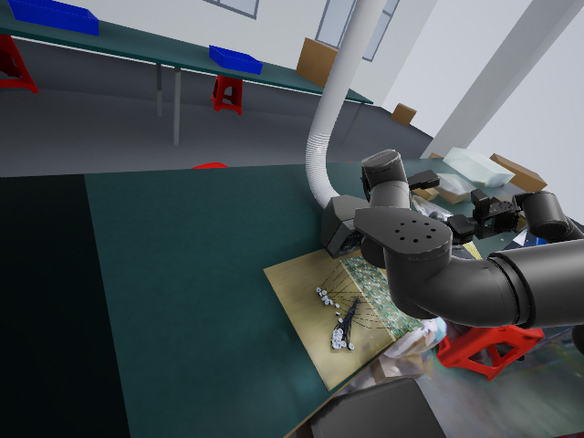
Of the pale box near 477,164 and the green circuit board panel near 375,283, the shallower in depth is the green circuit board panel.
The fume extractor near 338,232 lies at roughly 0.79m from the camera.
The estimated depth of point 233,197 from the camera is 0.89m.
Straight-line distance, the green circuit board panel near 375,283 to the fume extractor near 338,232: 0.20m.
